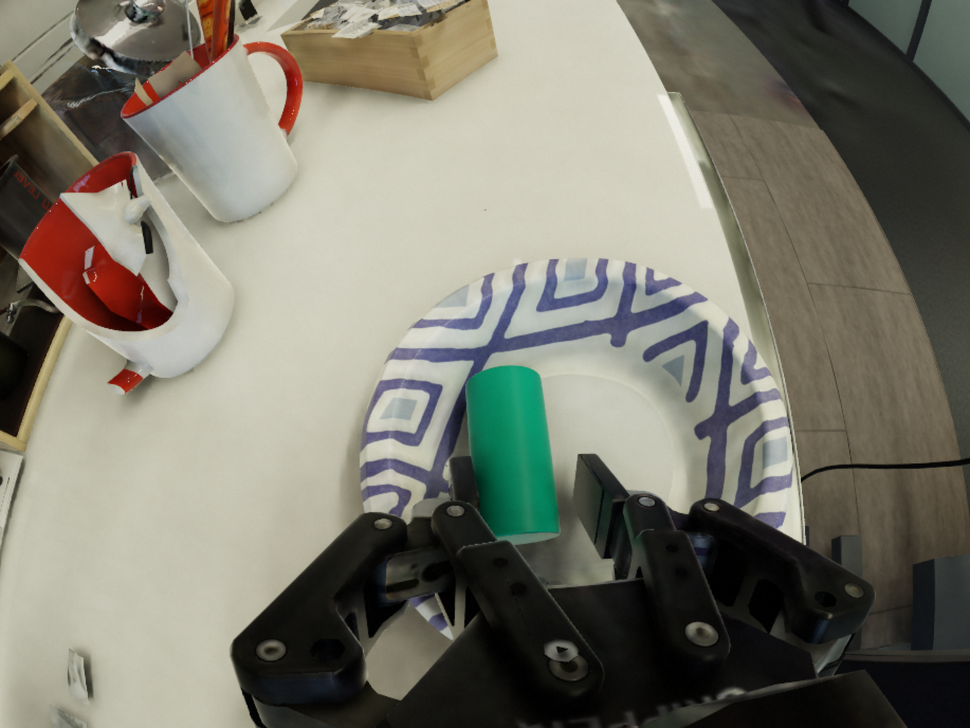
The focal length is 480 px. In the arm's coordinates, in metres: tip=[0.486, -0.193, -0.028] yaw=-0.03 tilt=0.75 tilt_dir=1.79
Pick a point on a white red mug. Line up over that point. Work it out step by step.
White red mug: pixel (203, 119)
Where the gripper would land: (522, 490)
Gap right in the image ≈ -0.153 m
Gap up in the image ≈ 0.203 m
Image right, in the arm's axes = (cos(yaw), sin(yaw)) = (cos(-0.03), sin(-0.03)) = (1.000, -0.030)
Image up, in the arm's axes = (-sin(yaw), cos(yaw)) = (0.030, 1.000)
Move = gap right × image right + gap up × image up = -0.153 × (1.000, -0.030) + 0.203 × (0.030, 1.000) = (-0.147, 0.208) m
Goal = tip + move = (0.486, -0.193) + (-0.147, 0.208) = (0.339, 0.015) m
Length of the move = √((-0.147)² + 0.208²) = 0.255 m
Lined up before the move (within 0.02 m)? 0.255 ≥ 0.02, so no
